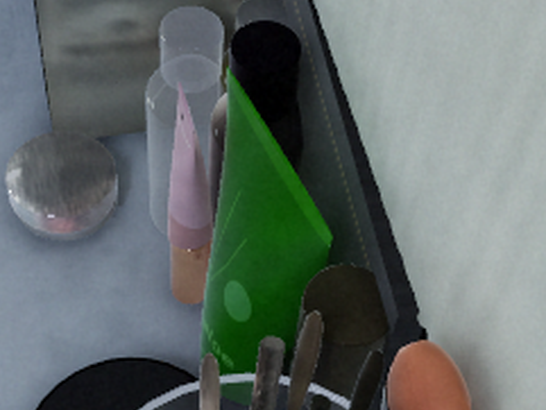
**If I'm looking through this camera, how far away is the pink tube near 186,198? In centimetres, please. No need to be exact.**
approx. 44cm

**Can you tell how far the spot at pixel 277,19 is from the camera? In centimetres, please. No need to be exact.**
approx. 44cm

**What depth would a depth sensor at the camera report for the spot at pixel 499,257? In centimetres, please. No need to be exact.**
approx. 27cm

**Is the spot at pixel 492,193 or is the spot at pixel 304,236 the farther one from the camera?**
the spot at pixel 304,236

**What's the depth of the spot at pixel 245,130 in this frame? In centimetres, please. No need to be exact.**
approx. 39cm

